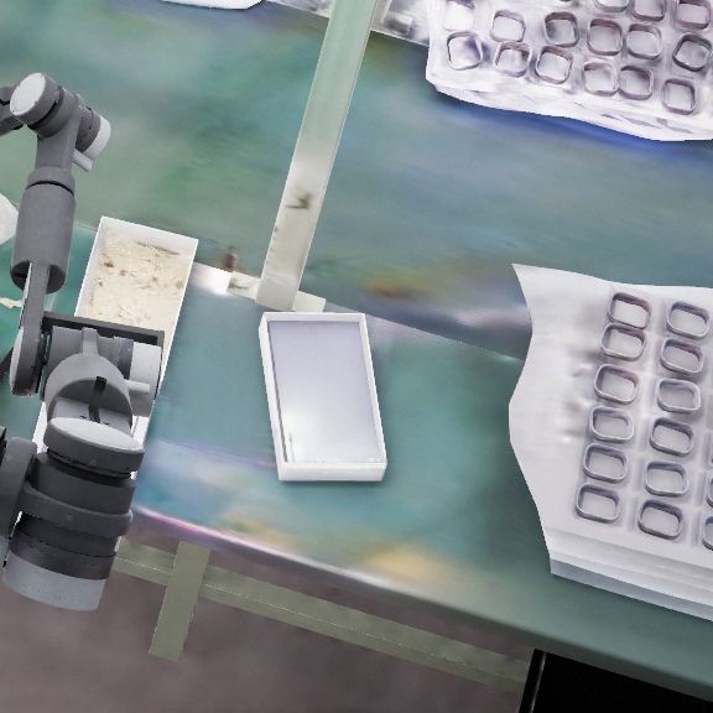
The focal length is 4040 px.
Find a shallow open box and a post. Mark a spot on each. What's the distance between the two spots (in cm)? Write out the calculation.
Shallow open box: pixel (318, 407), depth ≈ 444.3 cm
Post: pixel (285, 295), depth ≈ 452.0 cm
Gap across the image ≈ 12.9 cm
Depth gap = 452.0 - 444.3 = 7.7 cm
Straight-line distance = sqrt(gap across the image^2 + depth gap^2) = sqrt(12.9^2 + 7.7^2) = 15.0 cm
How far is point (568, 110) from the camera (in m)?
4.750
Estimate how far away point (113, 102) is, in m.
4.693
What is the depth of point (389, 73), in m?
4.777
